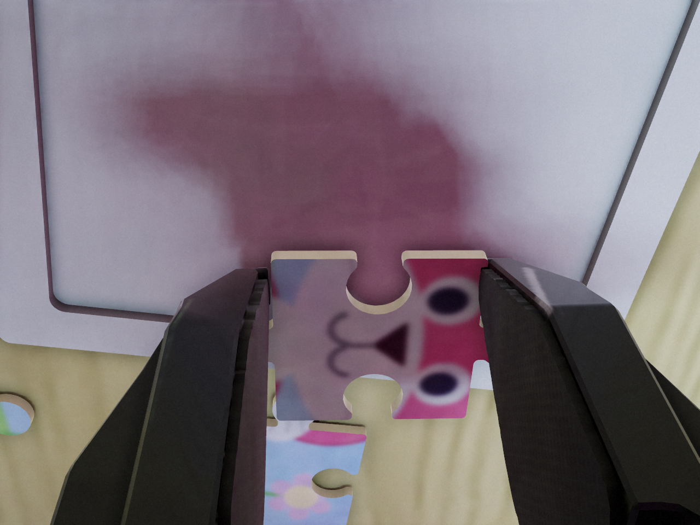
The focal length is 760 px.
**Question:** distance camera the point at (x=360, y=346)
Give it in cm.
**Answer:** 11.3 cm.

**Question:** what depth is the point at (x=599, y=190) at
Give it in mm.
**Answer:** 124 mm.

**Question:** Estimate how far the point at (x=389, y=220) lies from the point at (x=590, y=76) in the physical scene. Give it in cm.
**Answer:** 3.8 cm.

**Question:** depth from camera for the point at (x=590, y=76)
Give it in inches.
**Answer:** 4.5 in.

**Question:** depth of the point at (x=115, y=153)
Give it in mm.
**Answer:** 118 mm.

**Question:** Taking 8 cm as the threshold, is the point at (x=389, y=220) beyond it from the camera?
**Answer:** Yes.

